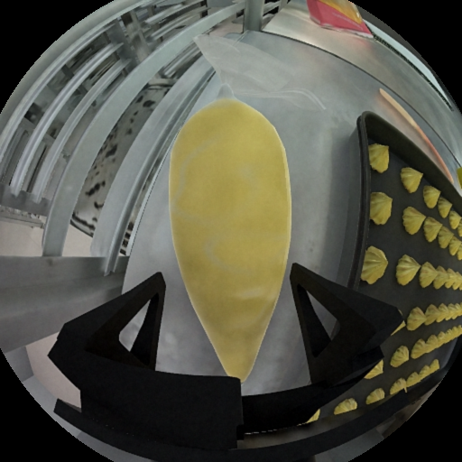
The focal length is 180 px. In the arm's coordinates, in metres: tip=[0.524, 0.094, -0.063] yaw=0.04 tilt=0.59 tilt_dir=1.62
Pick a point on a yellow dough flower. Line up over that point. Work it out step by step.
Yellow dough flower: pixel (414, 180)
Spot straight below the gripper: (227, 270)
Offset right in the image ≈ 0.230 m
Offset up in the image ≈ 0.084 m
Image right, in the arm's axes = (cos(yaw), sin(yaw)) = (cos(0.04), sin(0.04)) = (0.999, 0.040)
Image up, in the arm's axes = (-sin(yaw), cos(yaw)) = (-0.040, 0.999)
Move = offset right · image right + offset up · image up = 0.230 · (0.999, 0.040) + 0.084 · (-0.040, 0.999) = (0.226, 0.093) m
Target = tip + move = (0.524, 0.094) + (0.226, 0.093) = (0.750, 0.187) m
Distance to move = √(0.226² + 0.093²) = 0.244 m
Lined up before the move (within 0.02 m)? 0.244 ≥ 0.02, so no
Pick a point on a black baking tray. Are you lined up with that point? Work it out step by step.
Black baking tray: pixel (354, 211)
Spot straight below the gripper: (227, 270)
Offset right in the image ≈ 0.116 m
Offset up in the image ≈ 0.044 m
Image right, in the arm's axes = (cos(yaw), sin(yaw)) = (cos(0.04), sin(0.04)) = (0.999, 0.040)
Image up, in the arm's axes = (-sin(yaw), cos(yaw)) = (-0.040, 0.999)
Move = offset right · image right + offset up · image up = 0.116 · (0.999, 0.040) + 0.044 · (-0.040, 0.999) = (0.114, 0.049) m
Target = tip + move = (0.524, 0.094) + (0.114, 0.049) = (0.638, 0.143) m
Distance to move = √(0.114² + 0.049²) = 0.124 m
Lined up (within 0.02 m)? 0.124 ≥ 0.02, so no
